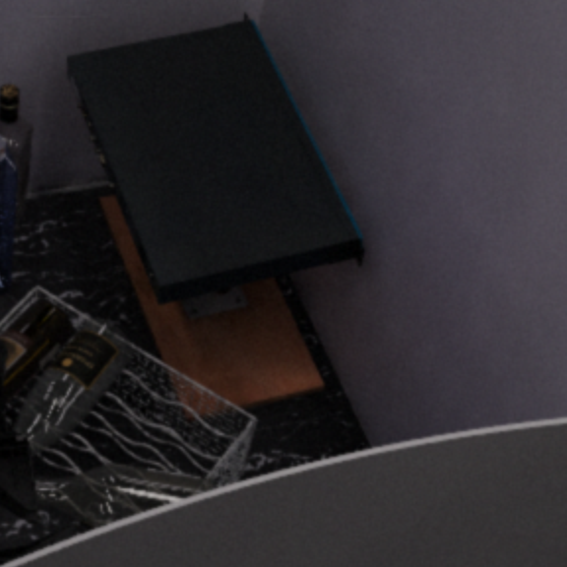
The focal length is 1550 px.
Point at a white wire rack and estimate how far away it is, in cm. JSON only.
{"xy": [249, 434], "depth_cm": 211.8}
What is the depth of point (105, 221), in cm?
247.2
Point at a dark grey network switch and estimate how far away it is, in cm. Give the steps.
Pixel: (211, 117)
Edges: (157, 38), (300, 395)
Apparent size = √((300 - 157)² + (395 - 38)²) = 385 px
Physical size ≈ 56.9 cm
Distance = focal length · physical size / apparent size = 1550 · 56.9 / 385 = 229.1 cm
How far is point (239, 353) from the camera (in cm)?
234.3
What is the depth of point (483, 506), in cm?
130.4
